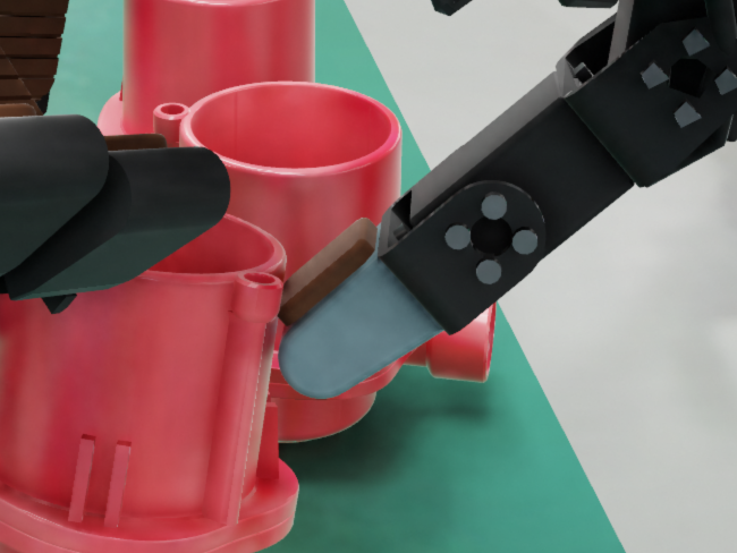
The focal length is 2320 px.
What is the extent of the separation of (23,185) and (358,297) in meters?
0.09

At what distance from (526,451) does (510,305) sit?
5.245 feet

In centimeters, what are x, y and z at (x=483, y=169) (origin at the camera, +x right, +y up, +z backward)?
(1.7, 1.6, -34.7)

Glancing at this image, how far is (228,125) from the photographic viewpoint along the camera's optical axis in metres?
0.48

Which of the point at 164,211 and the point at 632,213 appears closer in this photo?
the point at 164,211

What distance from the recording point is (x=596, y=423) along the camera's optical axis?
1911mm

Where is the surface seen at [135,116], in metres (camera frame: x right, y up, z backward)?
(-0.054, 0.037, -0.543)

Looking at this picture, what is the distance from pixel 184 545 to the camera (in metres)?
0.35

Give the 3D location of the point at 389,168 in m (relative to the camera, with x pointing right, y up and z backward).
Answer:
(0.004, 0.021, -0.457)

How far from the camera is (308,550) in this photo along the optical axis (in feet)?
1.48

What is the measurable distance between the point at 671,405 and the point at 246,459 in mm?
1605

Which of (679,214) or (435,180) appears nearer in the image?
(435,180)

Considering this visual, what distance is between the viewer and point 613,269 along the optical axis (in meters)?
2.15

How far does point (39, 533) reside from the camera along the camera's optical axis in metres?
0.35

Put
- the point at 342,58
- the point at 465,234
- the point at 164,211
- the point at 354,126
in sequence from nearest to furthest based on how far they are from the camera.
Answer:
the point at 164,211, the point at 465,234, the point at 354,126, the point at 342,58

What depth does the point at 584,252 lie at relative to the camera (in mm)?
2177

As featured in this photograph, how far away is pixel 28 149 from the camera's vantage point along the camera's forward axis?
278mm

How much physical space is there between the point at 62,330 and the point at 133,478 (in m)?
0.03

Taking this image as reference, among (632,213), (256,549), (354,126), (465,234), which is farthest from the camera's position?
(632,213)

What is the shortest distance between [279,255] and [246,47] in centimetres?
16.6

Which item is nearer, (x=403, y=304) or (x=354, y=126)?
(x=403, y=304)

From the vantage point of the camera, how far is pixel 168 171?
0.30m

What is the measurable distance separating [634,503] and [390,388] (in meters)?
1.33
